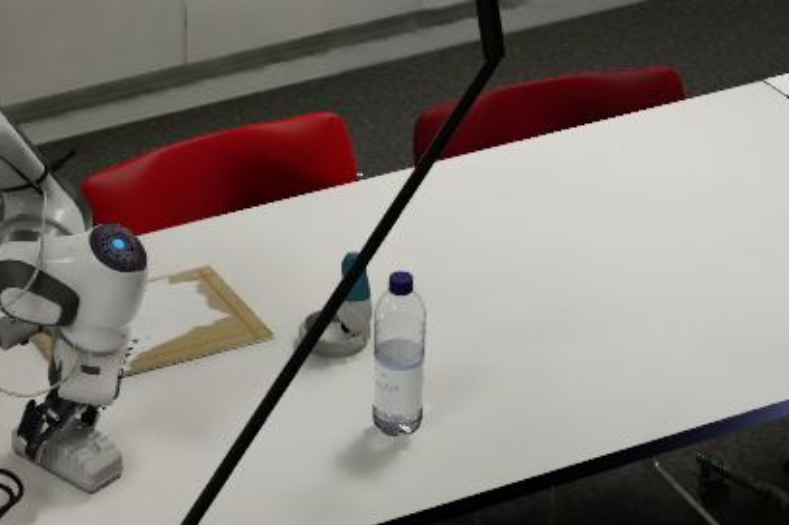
In reality, the water bottle near (408,350) is 0.06 m wide.
The water bottle near (408,350) is at a depth of 2.75 m.
